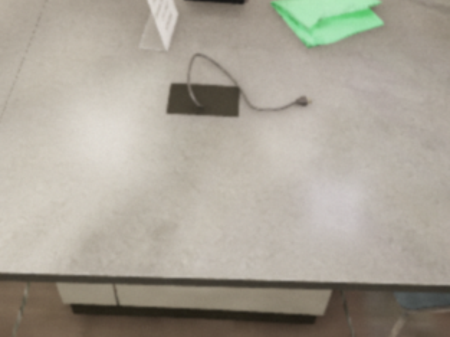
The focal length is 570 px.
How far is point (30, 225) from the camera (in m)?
1.328
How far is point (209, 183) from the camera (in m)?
1.452
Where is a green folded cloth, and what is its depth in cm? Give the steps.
Position in the image: (312, 15)
Opposite edges: (289, 25), (379, 4)
Span in the image = sqrt((379 - 289)^2 + (25 - 4)^2) = 92 px
Physical span: about 31.7 cm
Distance from the camera = focal length * physical span / span in the image = 570 * 31.7 / 92 = 196.4 cm
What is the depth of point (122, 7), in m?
1.904
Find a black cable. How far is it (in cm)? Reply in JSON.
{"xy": [301, 100], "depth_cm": 165.3}
